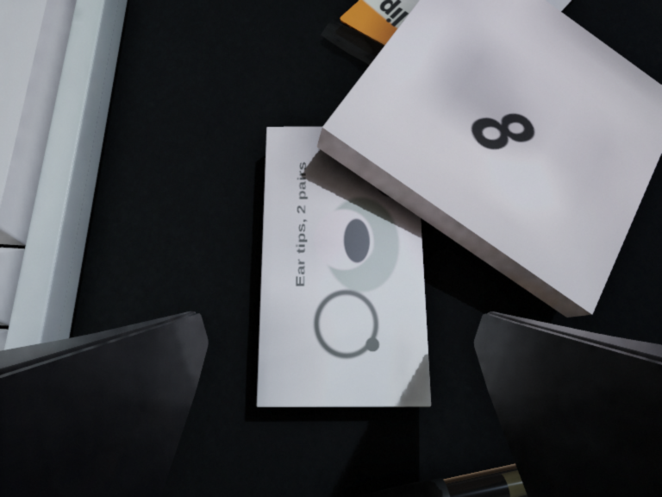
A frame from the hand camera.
From the camera, how far is the small white box at (x=372, y=342)? [centimeters] Answer: 12.6 centimetres
From the camera, how far is point (x=455, y=454)? [centimeters] Answer: 13.3 centimetres
From the camera, how far is point (x=362, y=111)? [centimeters] Answer: 12.5 centimetres
From the camera, how far is point (x=235, y=246)? [centimeters] Answer: 14.9 centimetres
